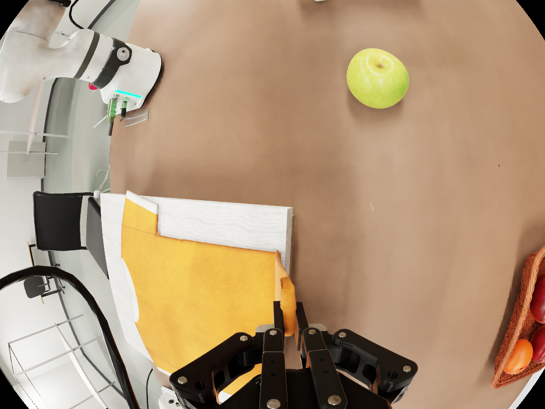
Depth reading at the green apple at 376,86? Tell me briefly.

The depth of the green apple at 376,86 is 21.0 centimetres.

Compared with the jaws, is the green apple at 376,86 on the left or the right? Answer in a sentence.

To reach the green apple at 376,86, the hand has to go right.

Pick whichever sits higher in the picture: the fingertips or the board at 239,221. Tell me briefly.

The board at 239,221 is higher in the picture.

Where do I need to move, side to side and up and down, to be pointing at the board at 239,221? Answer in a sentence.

For a straight-on approach to the board at 239,221, shift the end effector 5.2 centimetres to the left and 5.8 centimetres up.

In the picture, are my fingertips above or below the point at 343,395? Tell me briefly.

In the picture, the fingertips are above the point at 343,395.

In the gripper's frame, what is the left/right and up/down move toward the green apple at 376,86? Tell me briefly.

It's 10.9 centimetres to the right and 22.1 centimetres up.

